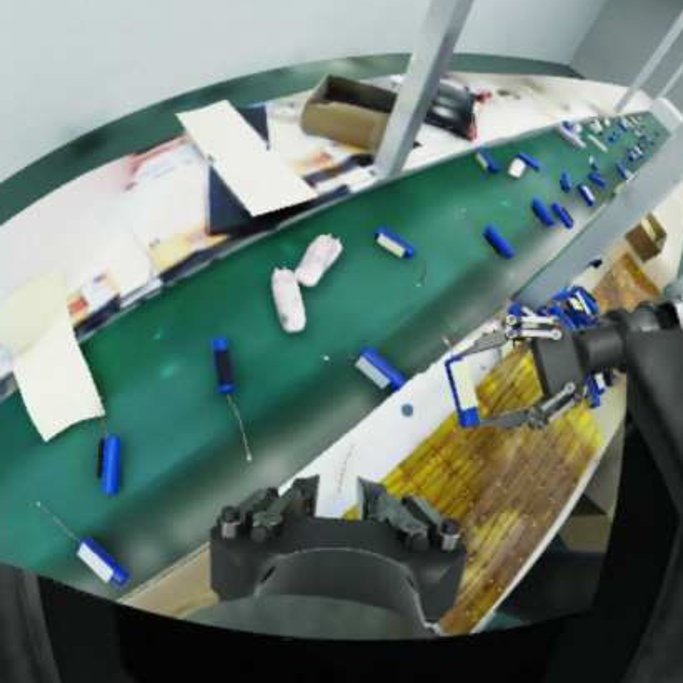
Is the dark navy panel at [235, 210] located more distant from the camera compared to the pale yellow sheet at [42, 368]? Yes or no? Yes
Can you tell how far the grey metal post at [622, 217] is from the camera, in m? 0.346 meters
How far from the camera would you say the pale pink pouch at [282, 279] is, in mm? 483 millimeters
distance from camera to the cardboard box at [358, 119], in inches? 23.4 inches
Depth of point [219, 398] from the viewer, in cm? 42.1 centimeters
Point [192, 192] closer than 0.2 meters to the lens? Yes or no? No
